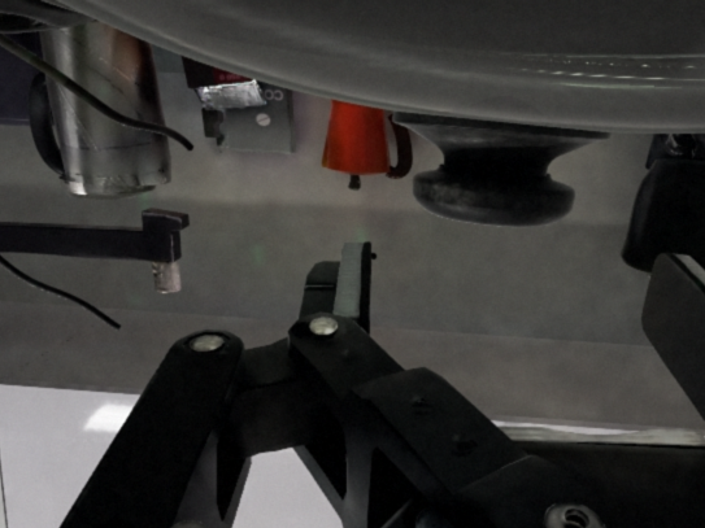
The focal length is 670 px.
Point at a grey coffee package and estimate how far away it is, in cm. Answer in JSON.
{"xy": [275, 131], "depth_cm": 101.9}
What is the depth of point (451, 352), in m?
1.037
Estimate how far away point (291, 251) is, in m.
1.118
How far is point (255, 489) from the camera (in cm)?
83.4
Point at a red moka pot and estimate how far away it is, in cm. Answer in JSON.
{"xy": [365, 131], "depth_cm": 91.9}
